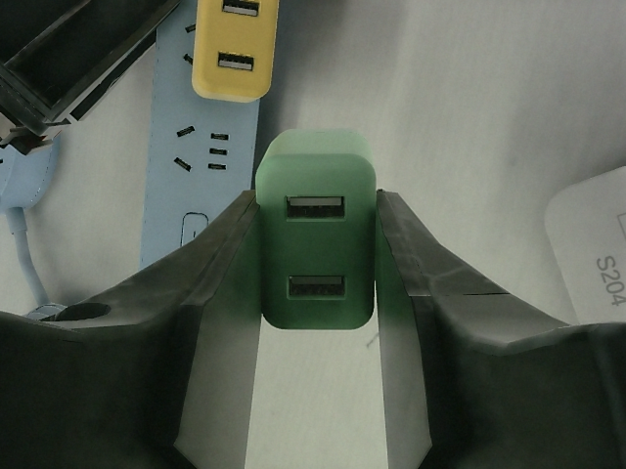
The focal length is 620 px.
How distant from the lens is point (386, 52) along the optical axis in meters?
0.246

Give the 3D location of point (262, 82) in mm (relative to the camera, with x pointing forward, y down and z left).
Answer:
(215, -53, 17)

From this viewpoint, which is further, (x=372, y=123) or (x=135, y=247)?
(x=135, y=247)

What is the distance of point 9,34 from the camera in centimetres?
23.0

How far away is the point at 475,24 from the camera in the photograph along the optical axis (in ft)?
0.740

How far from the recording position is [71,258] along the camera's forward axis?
37.3 centimetres

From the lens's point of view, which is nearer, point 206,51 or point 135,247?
point 206,51

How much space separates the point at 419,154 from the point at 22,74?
6.03 inches

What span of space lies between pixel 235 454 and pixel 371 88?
17.5cm

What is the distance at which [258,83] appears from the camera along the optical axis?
0.214 meters

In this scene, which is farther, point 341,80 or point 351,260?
point 341,80

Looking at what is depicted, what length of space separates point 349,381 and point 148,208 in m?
0.113

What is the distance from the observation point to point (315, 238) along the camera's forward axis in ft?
0.437

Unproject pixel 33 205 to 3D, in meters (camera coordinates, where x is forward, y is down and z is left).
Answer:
(0.392, -0.018, 0.177)

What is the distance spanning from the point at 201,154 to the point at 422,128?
0.092 metres

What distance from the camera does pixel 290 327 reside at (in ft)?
0.458

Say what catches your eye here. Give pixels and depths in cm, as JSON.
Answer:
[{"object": "yellow cube plug", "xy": [246, 76], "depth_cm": 21.3}, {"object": "green cube plug", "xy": [297, 255], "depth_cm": 13.4}]

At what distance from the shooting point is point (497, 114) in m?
0.223
